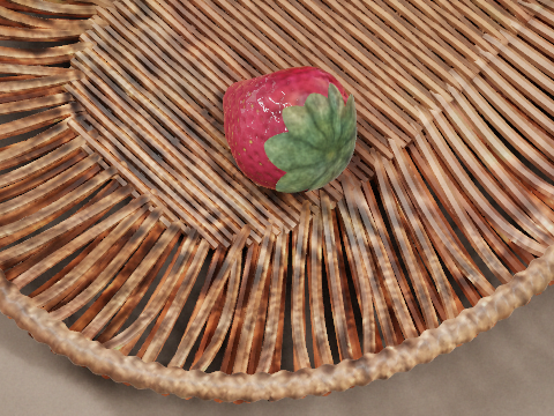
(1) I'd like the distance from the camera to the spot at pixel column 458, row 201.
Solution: 34.5 cm.
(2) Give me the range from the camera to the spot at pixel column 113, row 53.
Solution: 37.0 cm.
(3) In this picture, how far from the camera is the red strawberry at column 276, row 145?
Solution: 32.8 cm.
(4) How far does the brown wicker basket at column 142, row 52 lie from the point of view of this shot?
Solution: 36.9 cm.
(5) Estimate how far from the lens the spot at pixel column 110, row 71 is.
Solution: 36.7 cm.
